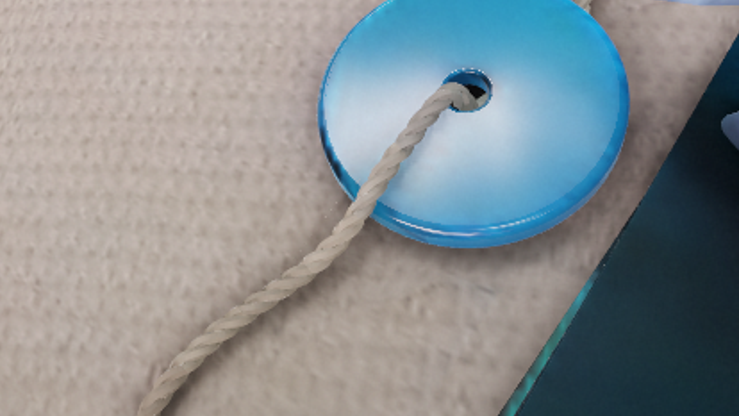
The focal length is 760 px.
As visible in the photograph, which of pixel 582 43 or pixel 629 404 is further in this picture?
pixel 582 43

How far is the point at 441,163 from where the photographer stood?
0.247 m

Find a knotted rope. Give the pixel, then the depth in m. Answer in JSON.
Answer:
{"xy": [377, 174], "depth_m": 0.243}

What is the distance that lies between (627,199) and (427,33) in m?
0.088

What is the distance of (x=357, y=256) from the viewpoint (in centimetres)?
25.2

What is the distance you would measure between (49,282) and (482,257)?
14.9 centimetres

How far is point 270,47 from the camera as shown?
11.64 inches

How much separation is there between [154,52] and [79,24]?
0.041m

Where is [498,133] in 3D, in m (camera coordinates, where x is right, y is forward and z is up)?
(0.042, 0.248, 0.024)

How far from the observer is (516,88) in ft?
0.831

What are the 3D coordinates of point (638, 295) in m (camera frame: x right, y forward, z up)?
(0.076, 0.221, -0.025)

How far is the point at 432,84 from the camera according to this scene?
0.259 meters

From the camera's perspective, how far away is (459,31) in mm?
267

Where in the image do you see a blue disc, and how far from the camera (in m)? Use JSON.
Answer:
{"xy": [502, 181], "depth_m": 0.241}

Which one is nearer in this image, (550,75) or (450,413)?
(450,413)

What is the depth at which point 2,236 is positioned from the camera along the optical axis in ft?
0.889

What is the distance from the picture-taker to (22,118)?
0.294m

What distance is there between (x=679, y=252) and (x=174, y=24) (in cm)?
20.8

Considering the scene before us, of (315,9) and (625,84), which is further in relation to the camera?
(315,9)
